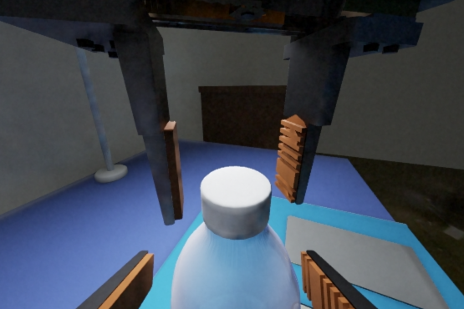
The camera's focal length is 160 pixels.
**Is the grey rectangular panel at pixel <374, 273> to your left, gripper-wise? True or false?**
false

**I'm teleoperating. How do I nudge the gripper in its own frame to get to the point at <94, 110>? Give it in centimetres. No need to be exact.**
27 to the left; 15 up; 24 forward

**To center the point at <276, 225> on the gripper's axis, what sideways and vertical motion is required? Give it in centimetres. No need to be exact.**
7 to the right; 4 down

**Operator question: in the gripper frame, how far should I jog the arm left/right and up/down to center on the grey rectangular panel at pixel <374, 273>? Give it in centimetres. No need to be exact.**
16 to the right; 7 down

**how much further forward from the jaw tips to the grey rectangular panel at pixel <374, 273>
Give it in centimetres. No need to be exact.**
11

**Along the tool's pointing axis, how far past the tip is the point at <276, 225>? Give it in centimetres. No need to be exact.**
18

